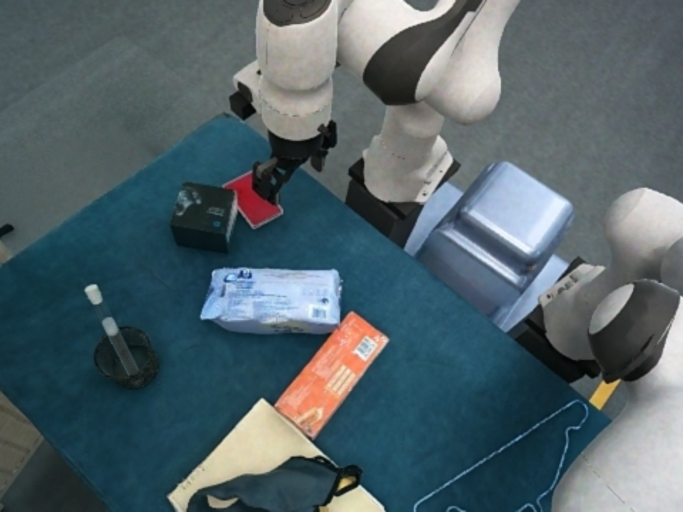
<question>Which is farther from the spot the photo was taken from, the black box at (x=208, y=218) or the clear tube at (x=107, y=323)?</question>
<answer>the black box</answer>
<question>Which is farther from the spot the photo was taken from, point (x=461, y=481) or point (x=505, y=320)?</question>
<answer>point (x=505, y=320)</answer>
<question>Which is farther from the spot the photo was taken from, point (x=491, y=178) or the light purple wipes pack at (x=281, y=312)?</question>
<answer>point (x=491, y=178)</answer>
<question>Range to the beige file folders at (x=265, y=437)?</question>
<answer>936 mm</answer>
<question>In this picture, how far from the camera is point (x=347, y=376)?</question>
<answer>959 mm</answer>
